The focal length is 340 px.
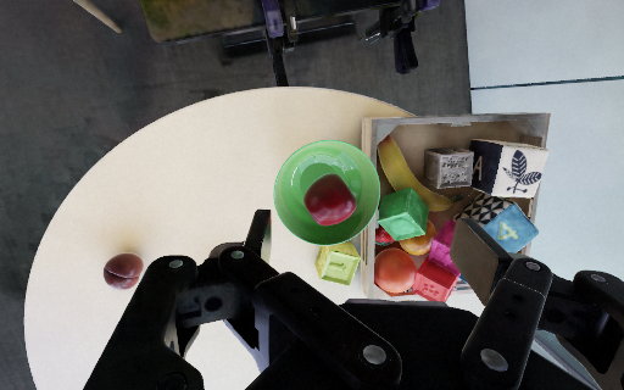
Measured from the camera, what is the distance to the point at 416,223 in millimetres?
511

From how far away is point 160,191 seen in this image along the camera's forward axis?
1.759 ft

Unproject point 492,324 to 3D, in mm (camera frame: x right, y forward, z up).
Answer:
(44, 83, -31)

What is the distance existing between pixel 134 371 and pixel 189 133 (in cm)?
48.9

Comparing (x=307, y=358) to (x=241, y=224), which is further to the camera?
(x=241, y=224)

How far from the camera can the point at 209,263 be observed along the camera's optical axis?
0.118 metres

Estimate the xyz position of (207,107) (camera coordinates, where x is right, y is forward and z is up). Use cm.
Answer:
(-15.5, 51.3, 13.0)

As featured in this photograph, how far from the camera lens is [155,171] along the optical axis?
1.729ft

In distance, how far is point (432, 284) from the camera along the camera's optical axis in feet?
1.790

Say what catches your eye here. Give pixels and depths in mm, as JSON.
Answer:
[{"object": "red cube", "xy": [439, 288], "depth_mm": 539}, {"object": "orange fruit", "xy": [391, 272], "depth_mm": 546}, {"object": "red apple", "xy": [329, 193], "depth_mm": 494}, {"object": "yellow banana", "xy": [405, 176], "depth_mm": 536}, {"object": "green cube", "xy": [406, 206], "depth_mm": 509}, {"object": "gray cube", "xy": [460, 165], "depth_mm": 527}]

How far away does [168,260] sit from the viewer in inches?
4.27

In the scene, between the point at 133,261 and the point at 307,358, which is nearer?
the point at 307,358

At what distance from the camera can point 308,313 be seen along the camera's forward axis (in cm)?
8.3

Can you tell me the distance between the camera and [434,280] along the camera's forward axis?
1.747 ft

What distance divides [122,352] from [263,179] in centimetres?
48.1

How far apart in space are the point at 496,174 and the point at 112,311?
2.134ft

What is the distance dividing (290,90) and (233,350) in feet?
1.526

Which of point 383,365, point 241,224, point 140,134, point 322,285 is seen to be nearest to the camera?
point 383,365
